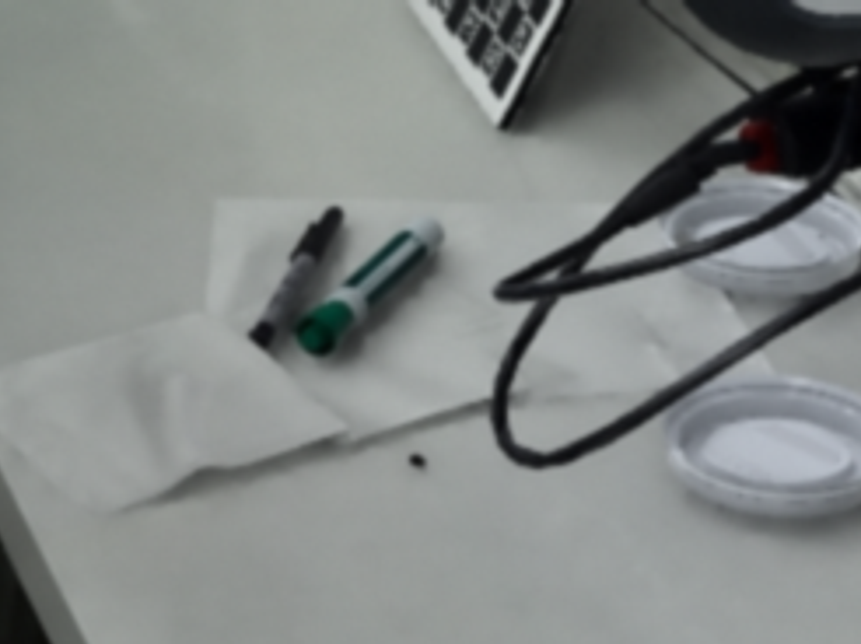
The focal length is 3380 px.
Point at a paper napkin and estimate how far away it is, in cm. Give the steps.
Pixel: (50, 411)
Edges: (21, 451), (279, 365)
Size in the image = sqrt((279 - 21)**2 + (451 - 365)**2) = 272 px
Actual size ~ 11.6 cm
Distance = focal length * actual size / size in the image = 3380 * 11.6 / 272 = 144.1 cm
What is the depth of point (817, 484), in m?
1.386
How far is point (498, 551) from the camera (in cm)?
132.6
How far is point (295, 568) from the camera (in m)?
1.301
